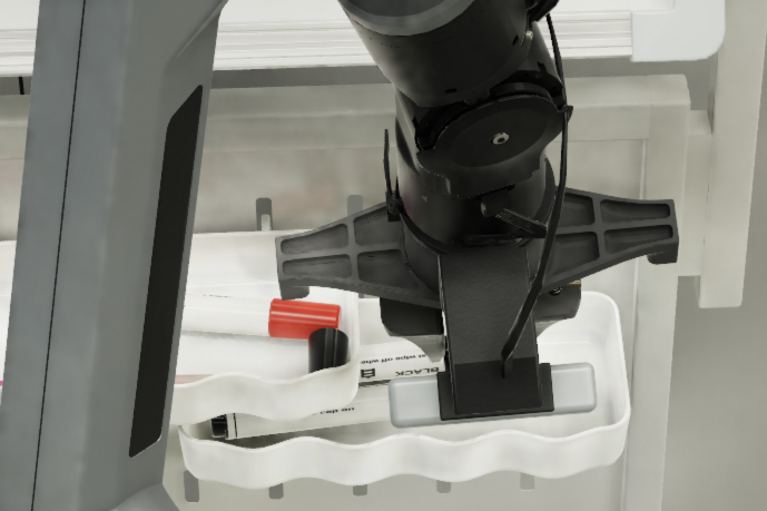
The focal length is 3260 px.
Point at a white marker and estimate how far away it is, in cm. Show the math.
Position in the image: (244, 311)
Edge pixels: (225, 332), (227, 296)
Size in pixels = √((227 - 225)² + (332 - 296)²) = 36 px
Physical size ≈ 1.6 cm
Depth = focal length × physical size / size in pixels = 3260 × 1.6 / 36 = 144.9 cm
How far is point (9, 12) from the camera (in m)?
1.30
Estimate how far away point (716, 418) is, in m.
1.96
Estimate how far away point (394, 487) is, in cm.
154.3
